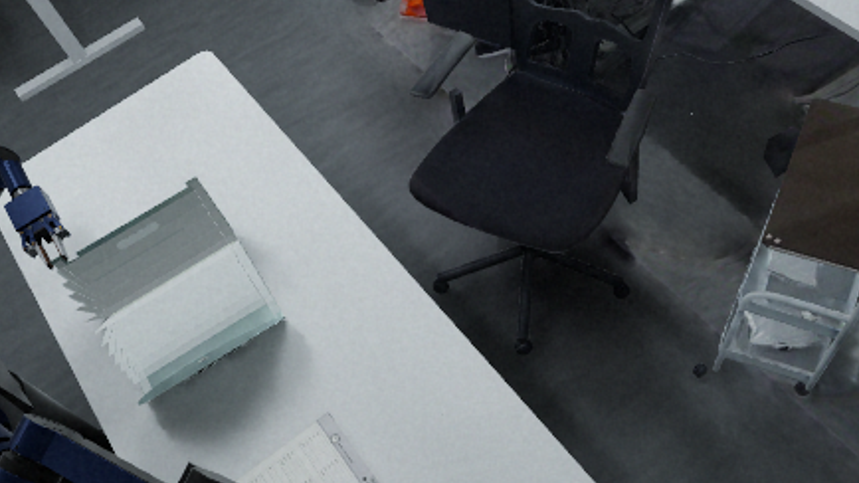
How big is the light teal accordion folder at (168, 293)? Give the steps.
Actual span ≈ 33.5 cm
Endpoints: (126, 223), (211, 365)
Span in pixels = √((211 − 126)² + (365 − 223)²) = 165 px
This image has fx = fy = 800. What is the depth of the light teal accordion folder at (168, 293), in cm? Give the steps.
Distance = focal length × actual span ÷ span in pixels = 800 × 33.5 ÷ 165 = 162.4 cm
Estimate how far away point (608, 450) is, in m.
2.257
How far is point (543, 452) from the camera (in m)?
1.476
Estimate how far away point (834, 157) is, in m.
1.787
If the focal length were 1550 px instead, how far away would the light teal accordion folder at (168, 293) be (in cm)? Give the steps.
Distance = focal length × actual span ÷ span in pixels = 1550 × 33.5 ÷ 165 = 314.7 cm
